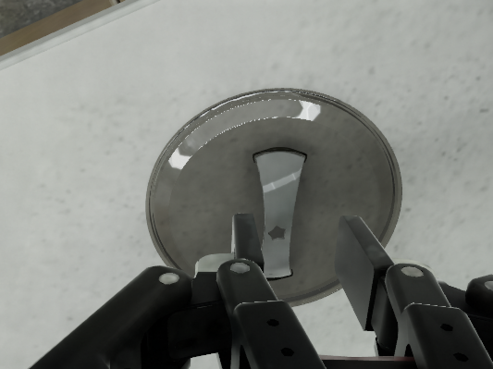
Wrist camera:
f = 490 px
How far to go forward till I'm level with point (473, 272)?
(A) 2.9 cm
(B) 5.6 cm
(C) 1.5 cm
B
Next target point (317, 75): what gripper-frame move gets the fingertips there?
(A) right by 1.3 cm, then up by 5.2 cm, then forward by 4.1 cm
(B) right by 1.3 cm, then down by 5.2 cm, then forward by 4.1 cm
A
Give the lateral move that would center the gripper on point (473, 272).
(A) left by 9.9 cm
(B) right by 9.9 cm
B
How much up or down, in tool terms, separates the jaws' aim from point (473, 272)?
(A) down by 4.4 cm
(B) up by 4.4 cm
A
